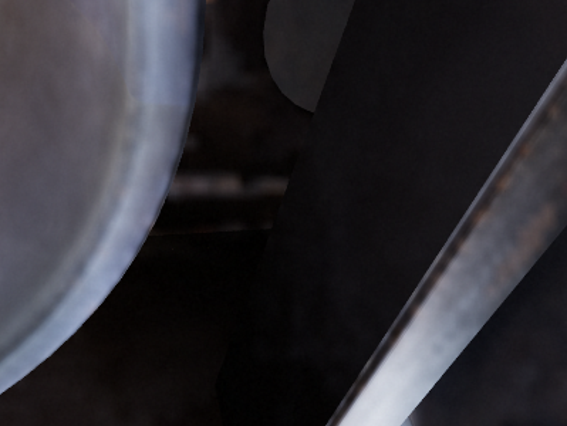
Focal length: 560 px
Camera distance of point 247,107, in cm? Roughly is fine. 30 centimetres
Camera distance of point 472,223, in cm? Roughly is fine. 8 centimetres
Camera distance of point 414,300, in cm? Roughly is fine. 9 centimetres
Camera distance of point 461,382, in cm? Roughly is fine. 12 centimetres
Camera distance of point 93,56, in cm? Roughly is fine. 16 centimetres
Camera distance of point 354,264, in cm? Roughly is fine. 14 centimetres
